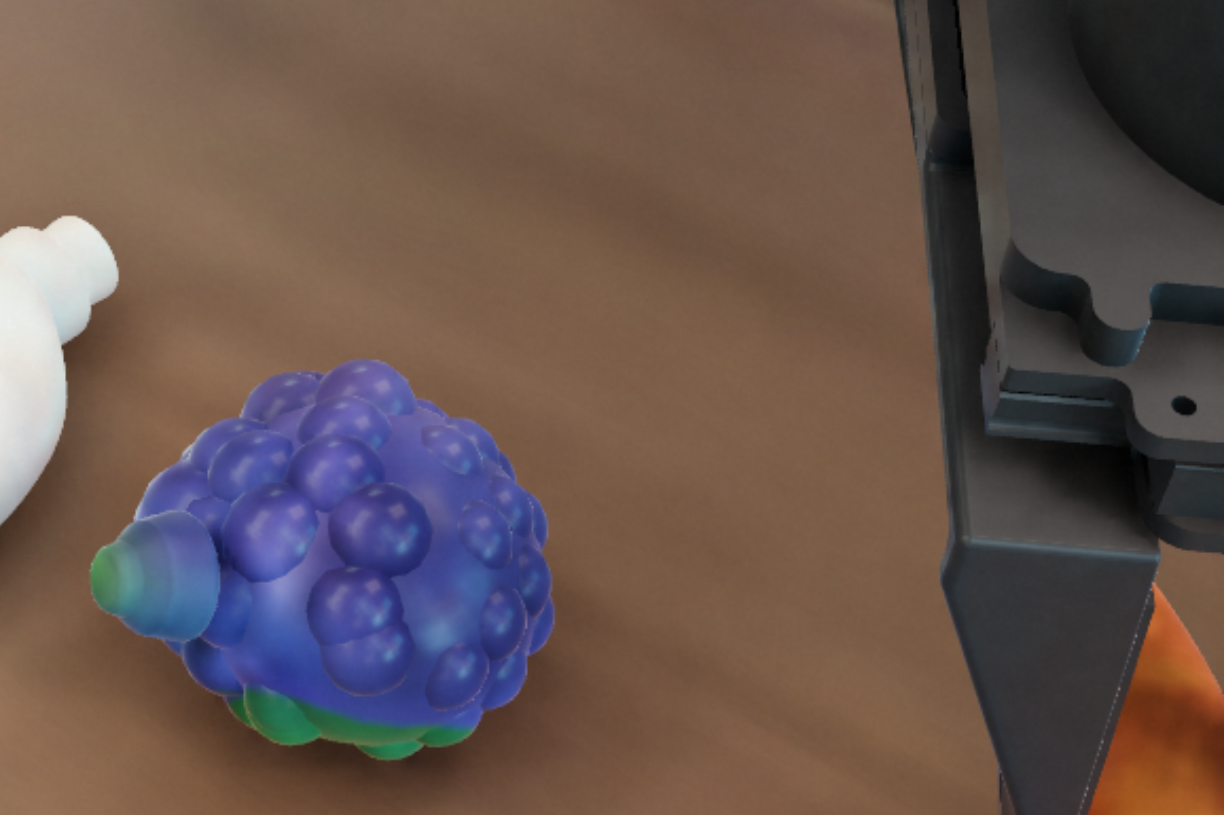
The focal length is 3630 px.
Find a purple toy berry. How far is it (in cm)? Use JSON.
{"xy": [394, 593], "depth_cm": 46.2}
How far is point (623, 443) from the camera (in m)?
0.542
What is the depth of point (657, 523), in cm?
52.9
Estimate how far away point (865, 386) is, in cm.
55.2
